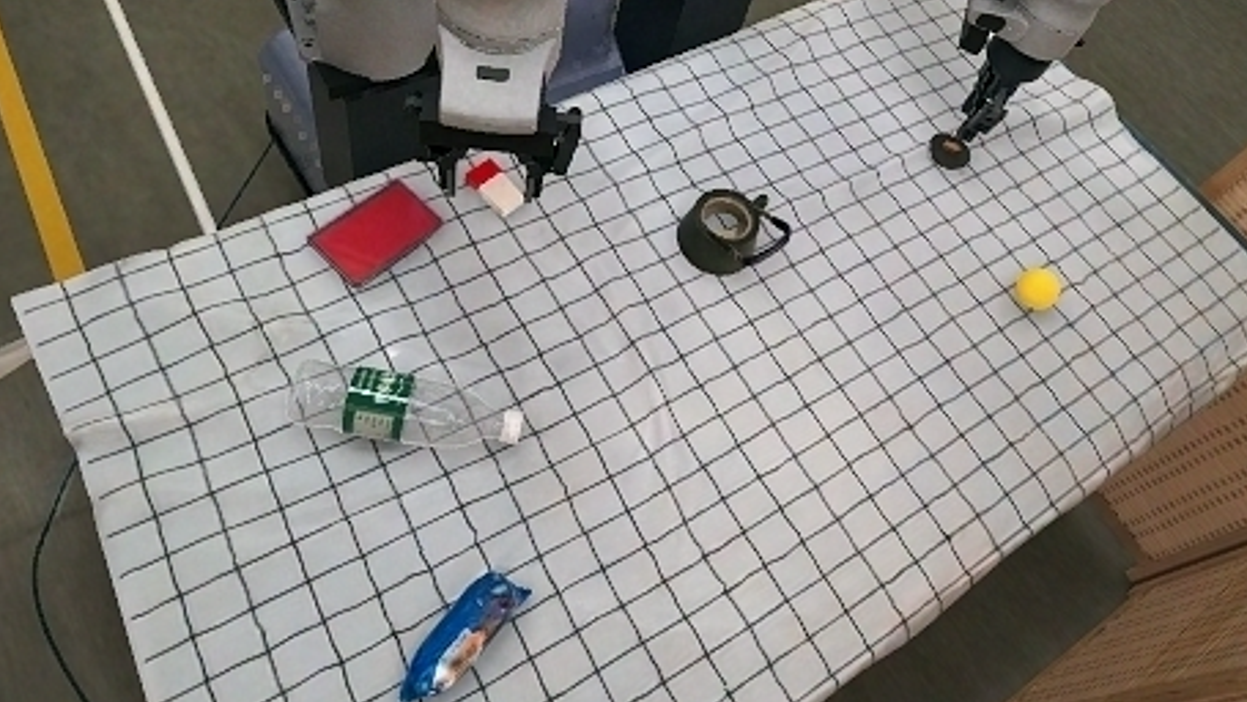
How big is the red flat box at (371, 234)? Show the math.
True span ~ 12.5 cm
Opposite edges: (328, 265), (421, 199)
Span in the image = sqrt((421 - 328)**2 + (265 - 199)**2) = 114 px
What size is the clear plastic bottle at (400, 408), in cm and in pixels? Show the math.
True span ~ 19.8 cm
Opposite edges: (287, 387), (503, 427)
Span in the image = sqrt((503 - 287)**2 + (427 - 387)**2) = 220 px
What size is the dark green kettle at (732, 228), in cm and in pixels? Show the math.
True span ~ 12.3 cm
Opposite edges: (688, 262), (769, 201)
Span in the image = sqrt((769 - 688)**2 + (262 - 201)**2) = 101 px
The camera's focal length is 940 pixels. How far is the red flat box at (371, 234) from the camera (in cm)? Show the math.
Distance from the camera = focal length * true span / span in the image = 940 * 12.5 / 114 = 103.1 cm
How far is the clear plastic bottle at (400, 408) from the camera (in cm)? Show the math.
Distance from the camera = focal length * true span / span in the image = 940 * 19.8 / 220 = 84.6 cm
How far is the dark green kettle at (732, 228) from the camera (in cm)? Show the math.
Distance from the camera = focal length * true span / span in the image = 940 * 12.3 / 101 = 114.5 cm
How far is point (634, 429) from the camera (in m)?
0.974
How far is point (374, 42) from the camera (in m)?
1.092
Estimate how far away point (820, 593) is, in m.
0.919
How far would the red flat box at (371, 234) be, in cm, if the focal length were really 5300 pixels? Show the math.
Distance from the camera = focal length * true span / span in the image = 5300 * 12.5 / 114 = 581.1 cm
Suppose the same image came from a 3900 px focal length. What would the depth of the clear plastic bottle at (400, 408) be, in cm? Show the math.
Distance from the camera = focal length * true span / span in the image = 3900 * 19.8 / 220 = 351.0 cm
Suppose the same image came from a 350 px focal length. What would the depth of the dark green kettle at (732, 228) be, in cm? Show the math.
Distance from the camera = focal length * true span / span in the image = 350 * 12.3 / 101 = 42.6 cm
